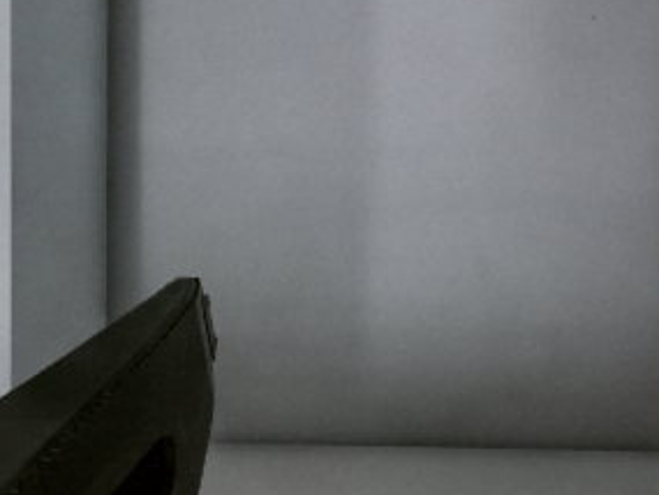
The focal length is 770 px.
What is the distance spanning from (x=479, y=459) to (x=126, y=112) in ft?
0.752

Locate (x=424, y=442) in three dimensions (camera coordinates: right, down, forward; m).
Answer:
(0.046, 0.092, 0.365)

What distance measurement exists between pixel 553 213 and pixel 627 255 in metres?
0.040

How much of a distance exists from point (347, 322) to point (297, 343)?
1.02 inches

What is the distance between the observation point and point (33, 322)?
0.314 meters

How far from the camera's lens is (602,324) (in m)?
0.349

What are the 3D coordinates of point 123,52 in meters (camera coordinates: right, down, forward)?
(-0.094, -0.091, 0.368)

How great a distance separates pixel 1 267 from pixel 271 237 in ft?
0.379

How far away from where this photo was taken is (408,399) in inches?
14.34

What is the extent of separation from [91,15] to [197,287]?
11.57 inches

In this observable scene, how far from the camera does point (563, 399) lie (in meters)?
0.355

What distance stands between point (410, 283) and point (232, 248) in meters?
0.085

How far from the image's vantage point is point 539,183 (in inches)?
13.67

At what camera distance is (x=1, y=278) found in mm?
297

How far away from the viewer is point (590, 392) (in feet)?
1.157

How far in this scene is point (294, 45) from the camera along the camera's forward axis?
0.357 meters

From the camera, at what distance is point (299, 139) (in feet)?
1.182

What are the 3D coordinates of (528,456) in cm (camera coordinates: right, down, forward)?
(9.2, 9.6, 34.9)
